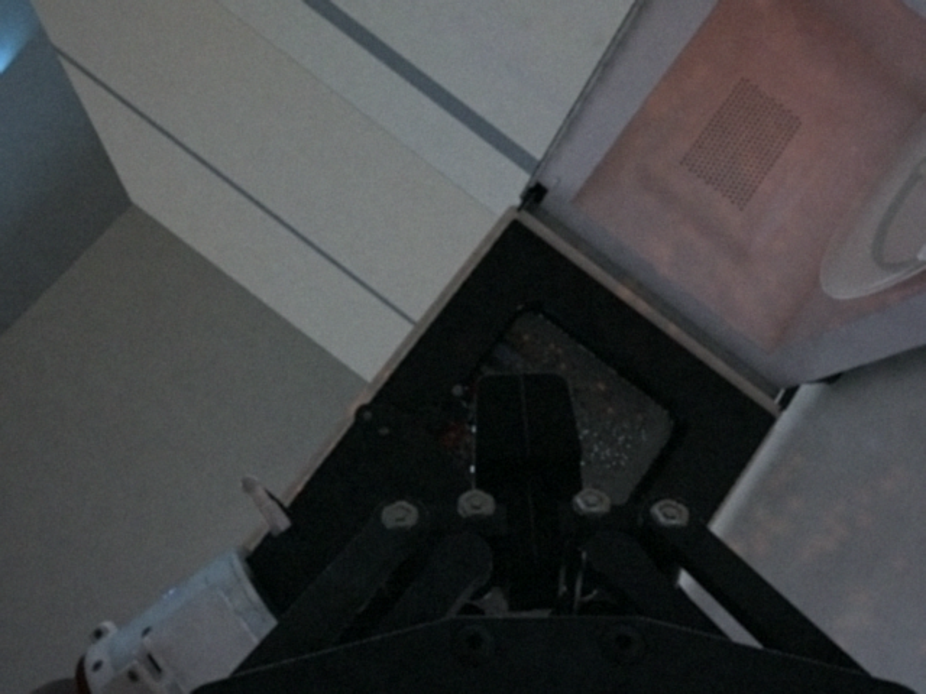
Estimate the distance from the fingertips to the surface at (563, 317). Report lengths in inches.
17.4 inches
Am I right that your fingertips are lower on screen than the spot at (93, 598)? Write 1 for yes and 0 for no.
0
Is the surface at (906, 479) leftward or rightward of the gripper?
right
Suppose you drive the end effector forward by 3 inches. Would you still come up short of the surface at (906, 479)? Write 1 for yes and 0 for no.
1
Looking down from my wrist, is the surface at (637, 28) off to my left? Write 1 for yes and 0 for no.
0
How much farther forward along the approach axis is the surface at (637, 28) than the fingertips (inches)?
12.3 inches
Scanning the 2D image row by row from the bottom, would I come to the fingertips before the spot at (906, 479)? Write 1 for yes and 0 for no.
0
